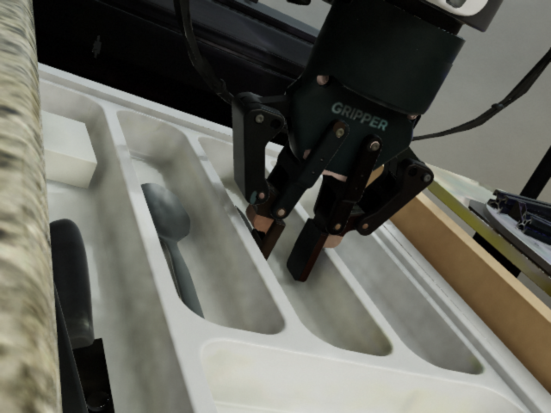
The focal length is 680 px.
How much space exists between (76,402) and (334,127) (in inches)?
8.87

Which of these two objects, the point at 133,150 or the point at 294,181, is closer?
the point at 294,181

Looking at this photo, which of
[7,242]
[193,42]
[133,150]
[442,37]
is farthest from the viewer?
[133,150]

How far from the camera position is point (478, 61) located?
2.077 metres

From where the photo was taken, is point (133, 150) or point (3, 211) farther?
point (133, 150)

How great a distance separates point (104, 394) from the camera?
0.242 metres

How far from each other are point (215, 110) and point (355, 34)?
1.463 metres

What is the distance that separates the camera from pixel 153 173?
514mm

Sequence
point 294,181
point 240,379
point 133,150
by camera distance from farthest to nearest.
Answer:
point 133,150
point 294,181
point 240,379

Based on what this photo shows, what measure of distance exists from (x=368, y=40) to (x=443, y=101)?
1.837 meters

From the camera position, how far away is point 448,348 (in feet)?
1.348

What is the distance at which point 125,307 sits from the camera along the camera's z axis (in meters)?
0.325

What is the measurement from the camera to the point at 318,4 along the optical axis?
72.05 inches

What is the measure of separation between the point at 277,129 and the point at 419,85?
0.078 meters

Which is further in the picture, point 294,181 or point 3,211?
point 294,181

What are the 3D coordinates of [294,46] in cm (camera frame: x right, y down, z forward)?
(4.1, -35.9, 152.1)

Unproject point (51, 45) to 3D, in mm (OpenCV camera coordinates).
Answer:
(-523, -376, 1587)

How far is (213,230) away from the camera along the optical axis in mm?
426

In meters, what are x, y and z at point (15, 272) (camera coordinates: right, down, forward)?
(-0.050, 0.013, 0.131)

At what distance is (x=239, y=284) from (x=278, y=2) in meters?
1.530

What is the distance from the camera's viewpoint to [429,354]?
0.423m

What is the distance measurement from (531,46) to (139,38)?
4.421 feet

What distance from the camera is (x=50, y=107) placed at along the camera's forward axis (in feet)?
1.612
